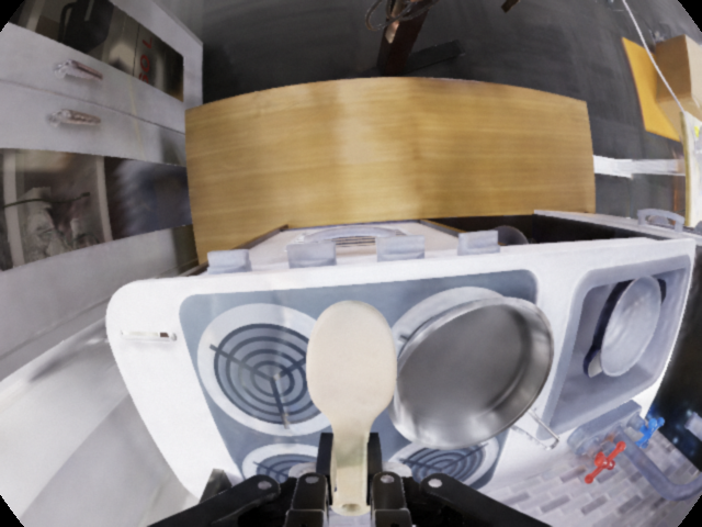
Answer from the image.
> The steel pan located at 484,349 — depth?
around 0.19 m
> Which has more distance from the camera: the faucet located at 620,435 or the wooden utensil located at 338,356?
the faucet
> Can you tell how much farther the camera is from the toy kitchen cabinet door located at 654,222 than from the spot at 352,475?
around 0.19 m
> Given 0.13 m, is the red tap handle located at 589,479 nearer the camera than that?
no
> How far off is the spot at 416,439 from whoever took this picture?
around 0.17 m
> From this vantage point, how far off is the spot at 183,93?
around 0.76 m
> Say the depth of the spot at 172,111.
around 0.70 m
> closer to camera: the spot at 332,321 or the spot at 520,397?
the spot at 332,321
